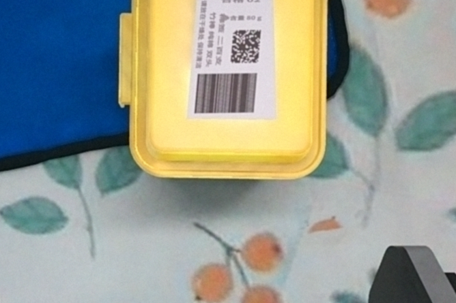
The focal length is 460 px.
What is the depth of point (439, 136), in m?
0.245
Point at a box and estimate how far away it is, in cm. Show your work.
Pixel: (213, 45)
Edge pixels: (119, 64), (326, 66)
Span in pixels = sqrt((326 - 119)^2 + (66 - 64)^2) = 207 px
Actual span: about 7.9 cm
Depth = focal length * actual span / span in pixels = 460 * 7.9 / 207 = 17.6 cm
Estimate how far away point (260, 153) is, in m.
0.167
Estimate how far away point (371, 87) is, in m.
0.245
